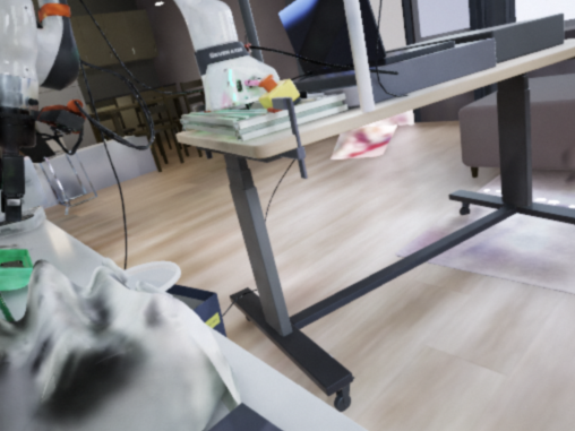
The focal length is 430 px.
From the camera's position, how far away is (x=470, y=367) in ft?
3.782

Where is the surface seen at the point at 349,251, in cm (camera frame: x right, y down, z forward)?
(28.1, 16.5, 195.3)

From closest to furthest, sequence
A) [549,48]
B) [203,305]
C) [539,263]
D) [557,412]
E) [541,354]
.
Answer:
[203,305] < [557,412] < [541,354] < [549,48] < [539,263]

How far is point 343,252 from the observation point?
76.94 inches

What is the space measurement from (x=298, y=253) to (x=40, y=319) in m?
1.759

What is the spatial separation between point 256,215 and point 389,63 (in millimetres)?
497

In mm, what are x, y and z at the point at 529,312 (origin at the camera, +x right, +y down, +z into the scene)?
(737, 297, 1308)

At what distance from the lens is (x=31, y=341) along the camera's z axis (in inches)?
11.98

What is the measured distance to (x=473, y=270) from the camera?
62.21 inches

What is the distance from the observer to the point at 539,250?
5.307ft

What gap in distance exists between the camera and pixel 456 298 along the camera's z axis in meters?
1.454

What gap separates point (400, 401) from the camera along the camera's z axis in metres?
1.095

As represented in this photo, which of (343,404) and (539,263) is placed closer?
(343,404)

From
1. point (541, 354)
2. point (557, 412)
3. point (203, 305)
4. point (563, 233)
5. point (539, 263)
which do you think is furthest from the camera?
point (563, 233)

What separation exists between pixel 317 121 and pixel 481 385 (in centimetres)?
78.1

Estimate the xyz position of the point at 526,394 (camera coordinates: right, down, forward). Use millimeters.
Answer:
(577, 431, 1034)

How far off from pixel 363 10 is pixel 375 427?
38.37 inches

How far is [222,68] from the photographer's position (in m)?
1.007

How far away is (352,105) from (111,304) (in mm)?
772

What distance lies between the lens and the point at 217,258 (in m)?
2.193

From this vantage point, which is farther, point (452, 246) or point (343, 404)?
point (452, 246)

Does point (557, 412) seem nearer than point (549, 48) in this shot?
Yes

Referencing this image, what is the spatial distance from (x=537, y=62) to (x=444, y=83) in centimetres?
27.5
